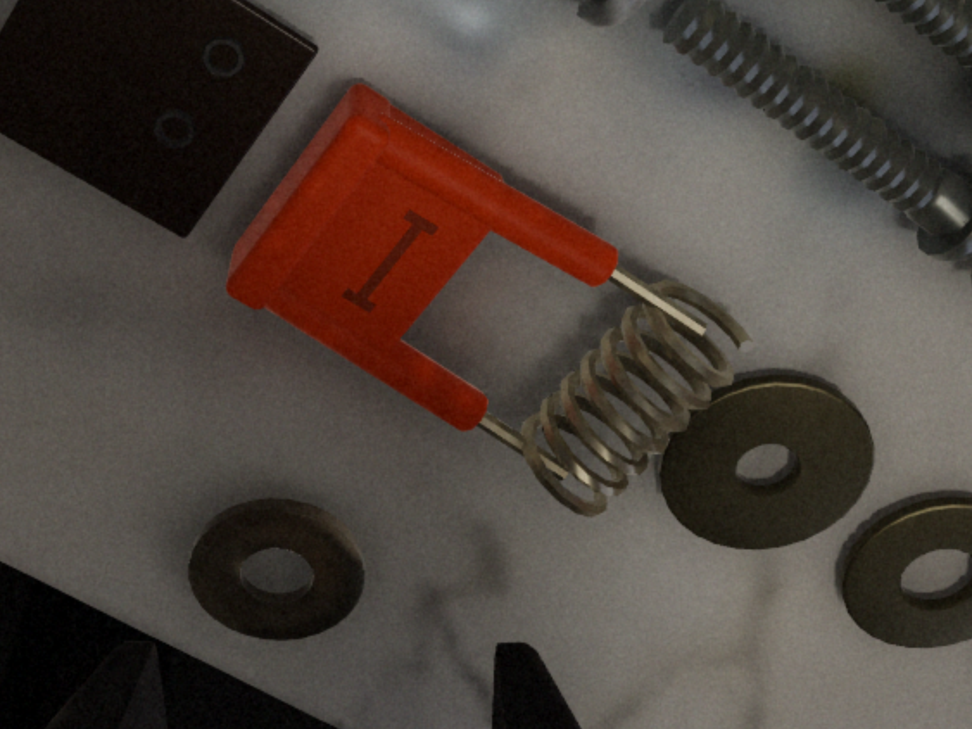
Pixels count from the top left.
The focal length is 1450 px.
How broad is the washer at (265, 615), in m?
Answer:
I'd say 0.018 metres.
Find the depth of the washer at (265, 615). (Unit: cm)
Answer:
I'd estimate 15.2 centimetres.
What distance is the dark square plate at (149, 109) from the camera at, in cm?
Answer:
It's about 12.2 centimetres away.
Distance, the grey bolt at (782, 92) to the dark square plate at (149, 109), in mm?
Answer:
The distance is about 52 millimetres.
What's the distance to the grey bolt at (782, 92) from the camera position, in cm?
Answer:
Estimated at 11.7 centimetres.
